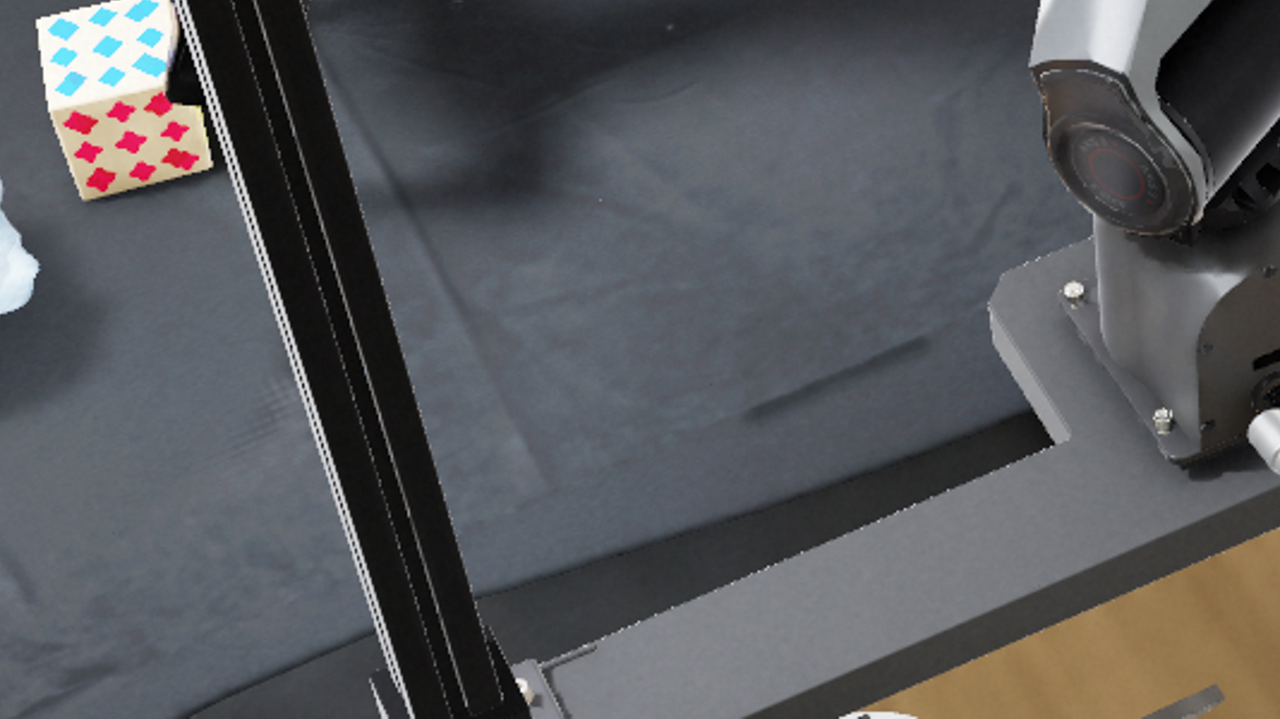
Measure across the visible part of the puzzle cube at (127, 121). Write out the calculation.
True size ~ 7.7 cm
Edge pixels: (98, 5), (143, 185)
Apparent size = sqrt((143 - 98)**2 + (185 - 5)**2) = 186 px
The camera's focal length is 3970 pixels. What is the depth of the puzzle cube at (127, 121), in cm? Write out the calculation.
Distance = focal length * true size / apparent size = 3970 * 7.7 / 186 = 164.3 cm
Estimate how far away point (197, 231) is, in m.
1.64
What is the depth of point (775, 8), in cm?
166.9
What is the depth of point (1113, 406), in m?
1.45
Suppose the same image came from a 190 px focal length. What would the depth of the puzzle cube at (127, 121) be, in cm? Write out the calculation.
Distance = focal length * true size / apparent size = 190 * 7.7 / 186 = 7.9 cm
